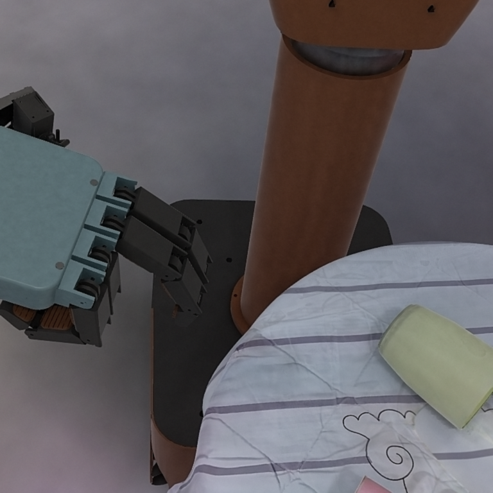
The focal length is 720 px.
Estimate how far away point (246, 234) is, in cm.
141.0
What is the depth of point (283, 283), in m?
1.122
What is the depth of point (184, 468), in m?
1.191
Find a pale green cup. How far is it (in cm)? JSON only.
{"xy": [406, 345], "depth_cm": 68.1}
